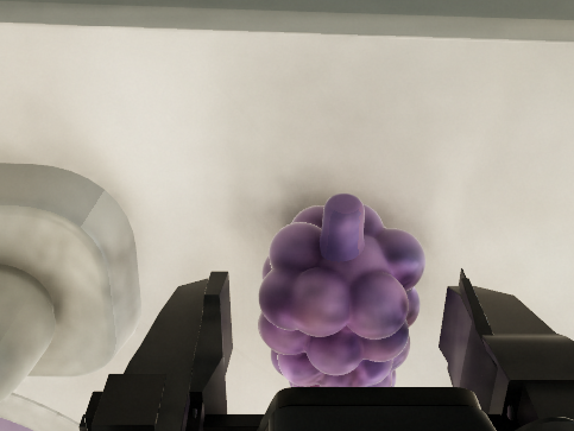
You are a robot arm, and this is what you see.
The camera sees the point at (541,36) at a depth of 15.3 cm.
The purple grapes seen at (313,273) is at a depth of 14.6 cm.
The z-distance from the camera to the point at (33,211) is 15.8 cm.
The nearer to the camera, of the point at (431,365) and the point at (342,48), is the point at (342,48).
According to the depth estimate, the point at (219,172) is 16.8 cm from the camera.
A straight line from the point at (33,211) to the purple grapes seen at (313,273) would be 6.7 cm long.
